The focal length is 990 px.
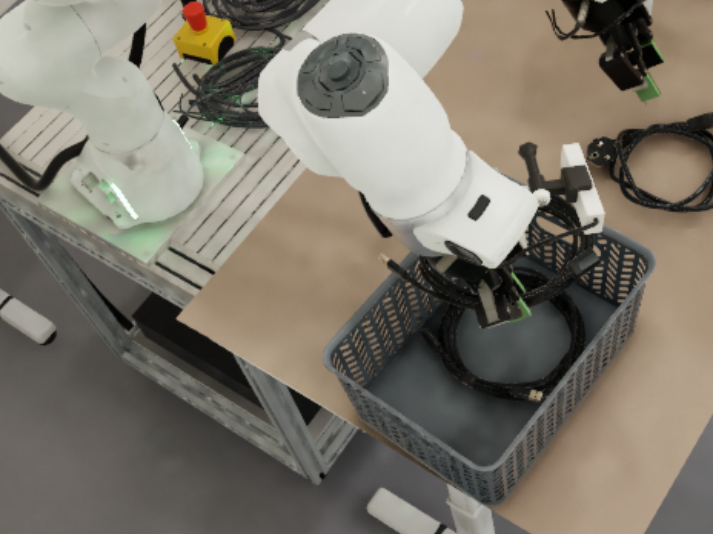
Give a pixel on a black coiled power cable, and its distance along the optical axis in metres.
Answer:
(695, 131), 1.250 metres

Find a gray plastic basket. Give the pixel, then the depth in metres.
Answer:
(470, 430), 1.085 metres

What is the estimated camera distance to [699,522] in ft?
6.157

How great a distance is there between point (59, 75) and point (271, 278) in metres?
0.368

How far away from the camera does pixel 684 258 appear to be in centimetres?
116.6

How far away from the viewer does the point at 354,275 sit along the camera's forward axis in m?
1.234

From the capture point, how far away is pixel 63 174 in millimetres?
1597

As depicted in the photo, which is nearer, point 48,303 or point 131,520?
point 131,520

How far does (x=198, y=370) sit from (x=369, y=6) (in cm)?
143.9

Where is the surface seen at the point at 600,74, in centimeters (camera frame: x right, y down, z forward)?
(33.1, -26.2, 134.6)

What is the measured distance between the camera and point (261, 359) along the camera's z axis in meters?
1.189

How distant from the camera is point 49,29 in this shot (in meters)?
1.210

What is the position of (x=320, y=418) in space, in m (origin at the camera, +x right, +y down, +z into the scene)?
(-0.072, 0.302, 1.975)

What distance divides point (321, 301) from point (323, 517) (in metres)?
0.916

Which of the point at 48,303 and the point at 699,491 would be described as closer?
the point at 699,491

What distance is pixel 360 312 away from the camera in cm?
104.6

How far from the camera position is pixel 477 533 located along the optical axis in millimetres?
1610

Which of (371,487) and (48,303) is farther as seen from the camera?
(48,303)

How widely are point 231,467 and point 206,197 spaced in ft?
2.604
